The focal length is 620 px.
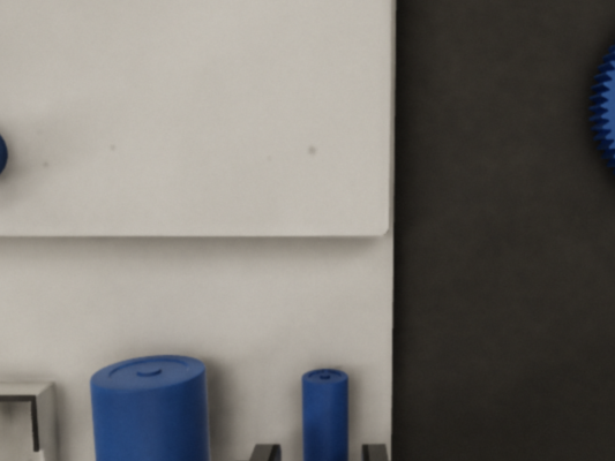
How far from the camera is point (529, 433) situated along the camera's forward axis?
205 mm

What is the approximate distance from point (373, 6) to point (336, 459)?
0.14m

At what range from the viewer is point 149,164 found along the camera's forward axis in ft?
0.61

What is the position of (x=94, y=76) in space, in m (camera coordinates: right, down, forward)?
(-0.061, -0.044, 0.184)

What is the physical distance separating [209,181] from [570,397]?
138 mm

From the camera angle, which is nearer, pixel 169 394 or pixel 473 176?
pixel 169 394

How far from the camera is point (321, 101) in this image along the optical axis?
0.18 m

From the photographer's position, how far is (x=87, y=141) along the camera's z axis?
0.19m

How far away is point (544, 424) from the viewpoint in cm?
20.5

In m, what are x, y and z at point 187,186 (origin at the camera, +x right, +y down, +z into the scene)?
(-0.035, -0.013, 0.185)

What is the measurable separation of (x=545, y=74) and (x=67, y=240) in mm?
160

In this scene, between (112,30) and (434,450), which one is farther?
(434,450)

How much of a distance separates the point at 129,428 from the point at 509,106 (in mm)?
149

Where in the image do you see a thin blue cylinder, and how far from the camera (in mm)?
(328, 444), 188 mm

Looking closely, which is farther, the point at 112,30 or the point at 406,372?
the point at 406,372

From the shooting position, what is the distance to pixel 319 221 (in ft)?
0.60

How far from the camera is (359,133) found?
0.590 feet

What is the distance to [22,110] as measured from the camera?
7.32 inches
